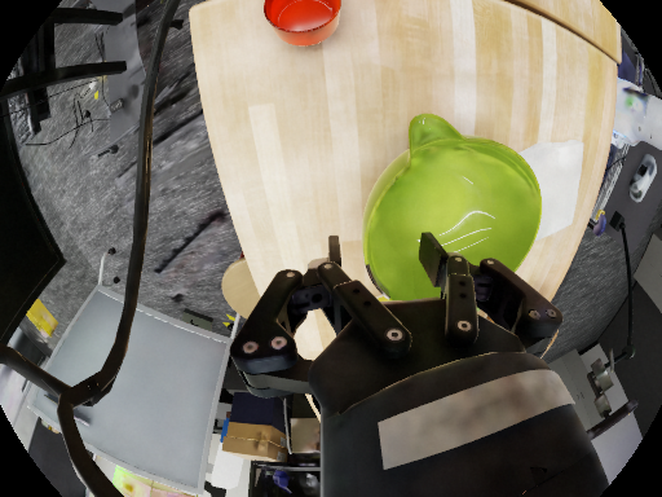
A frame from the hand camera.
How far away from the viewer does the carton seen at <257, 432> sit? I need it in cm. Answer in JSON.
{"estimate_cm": 120.0}
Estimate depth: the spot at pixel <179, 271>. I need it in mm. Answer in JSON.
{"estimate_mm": 1589}
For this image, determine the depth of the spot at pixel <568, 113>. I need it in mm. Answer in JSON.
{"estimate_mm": 192}
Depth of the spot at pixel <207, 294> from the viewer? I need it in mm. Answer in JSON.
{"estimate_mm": 1725}
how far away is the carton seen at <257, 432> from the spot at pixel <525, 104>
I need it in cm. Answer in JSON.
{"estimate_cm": 176.4}
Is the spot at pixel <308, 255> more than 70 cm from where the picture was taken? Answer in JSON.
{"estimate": false}
